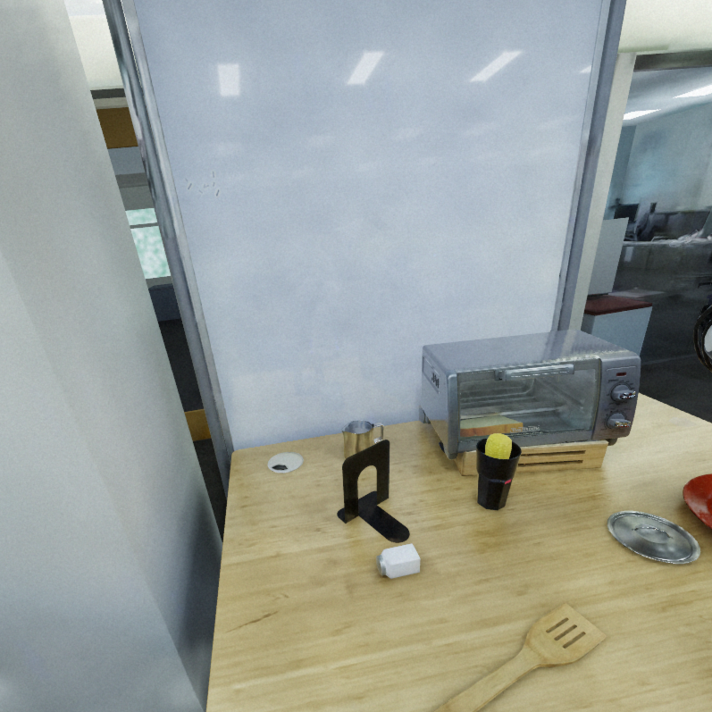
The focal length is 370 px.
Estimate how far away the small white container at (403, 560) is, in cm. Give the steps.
Physical span: about 7.2 cm
Edges: (377, 566), (419, 557)
Apparent span = sqrt((419 - 377)^2 + (566 - 557)^2) = 43 px
Distance from the camera = focal length * physical span / apparent span = 370 * 7.2 / 43 = 62.0 cm
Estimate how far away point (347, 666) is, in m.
0.499
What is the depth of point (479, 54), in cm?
79.7
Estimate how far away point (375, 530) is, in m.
0.713
